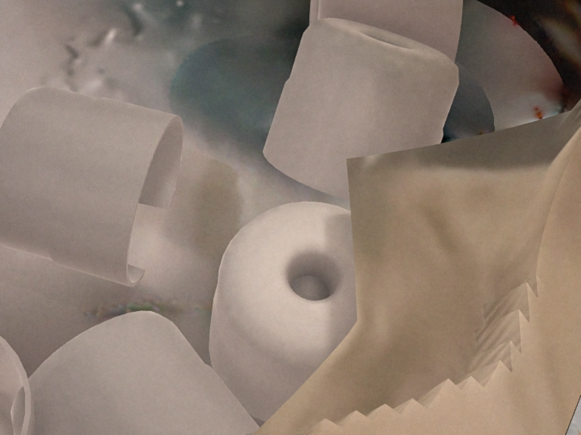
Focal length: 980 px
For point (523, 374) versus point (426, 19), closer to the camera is point (523, 374).
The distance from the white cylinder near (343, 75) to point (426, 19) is 60 millimeters.
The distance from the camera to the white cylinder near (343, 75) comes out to 325 millimeters.
